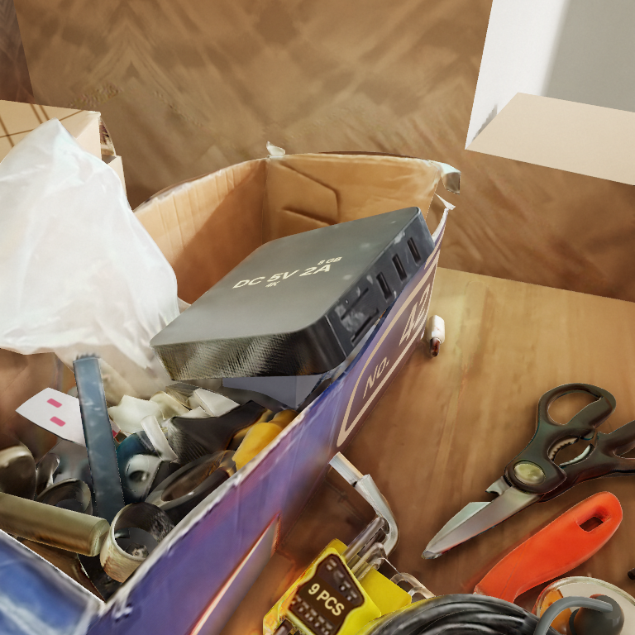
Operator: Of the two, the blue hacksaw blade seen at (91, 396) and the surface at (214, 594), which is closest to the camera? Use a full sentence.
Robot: Of the blue hacksaw blade seen at (91, 396) and the surface at (214, 594), the camera is closer to the surface at (214, 594).
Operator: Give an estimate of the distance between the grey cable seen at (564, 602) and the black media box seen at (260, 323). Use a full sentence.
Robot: The estimated distance from the black media box seen at (260, 323) to the grey cable seen at (564, 602) is 6.4 in.
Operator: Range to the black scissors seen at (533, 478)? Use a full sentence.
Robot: Seen from the camera, the black scissors seen at (533, 478) lie at a depth of 13.3 in.
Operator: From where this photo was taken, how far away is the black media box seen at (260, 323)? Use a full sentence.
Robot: The distance from the camera to the black media box seen at (260, 323) comes out to 10.9 in.
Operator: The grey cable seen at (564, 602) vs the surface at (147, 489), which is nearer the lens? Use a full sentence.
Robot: The nearer to the camera, of the grey cable seen at (564, 602) and the surface at (147, 489), is the grey cable seen at (564, 602).
